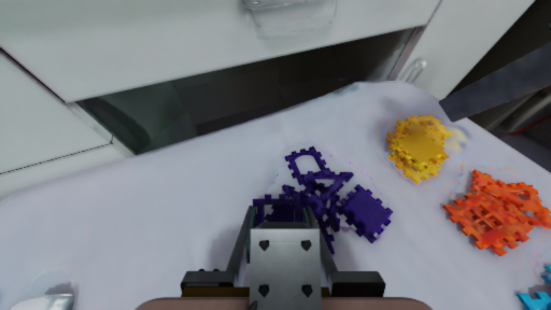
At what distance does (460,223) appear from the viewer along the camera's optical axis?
193 millimetres

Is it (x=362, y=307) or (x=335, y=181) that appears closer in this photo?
(x=362, y=307)

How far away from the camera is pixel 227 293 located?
0.277 ft

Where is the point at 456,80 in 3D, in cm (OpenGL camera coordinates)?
(49.7, 20.5, -48.2)

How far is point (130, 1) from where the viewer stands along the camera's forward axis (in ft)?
0.467

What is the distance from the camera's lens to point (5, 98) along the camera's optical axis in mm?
156

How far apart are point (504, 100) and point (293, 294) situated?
0.627 ft

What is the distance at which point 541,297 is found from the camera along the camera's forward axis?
155 mm

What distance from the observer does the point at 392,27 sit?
264mm

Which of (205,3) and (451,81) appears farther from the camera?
(451,81)

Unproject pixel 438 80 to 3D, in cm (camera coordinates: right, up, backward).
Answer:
(40.9, 18.8, -44.1)

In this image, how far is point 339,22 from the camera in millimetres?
225

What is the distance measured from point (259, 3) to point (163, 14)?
0.087 m

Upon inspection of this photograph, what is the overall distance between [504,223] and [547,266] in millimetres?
48

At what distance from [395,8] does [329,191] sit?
26.6cm

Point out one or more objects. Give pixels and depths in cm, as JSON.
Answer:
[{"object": "purple toy tile", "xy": [336, 228], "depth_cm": 19.2}, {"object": "purple building tile", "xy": [324, 195], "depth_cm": 20.9}, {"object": "orange toy tile", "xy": [517, 187], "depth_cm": 20.8}]

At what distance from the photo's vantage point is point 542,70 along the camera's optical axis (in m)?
0.107

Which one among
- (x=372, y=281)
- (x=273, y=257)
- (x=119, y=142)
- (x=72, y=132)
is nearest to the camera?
(x=273, y=257)
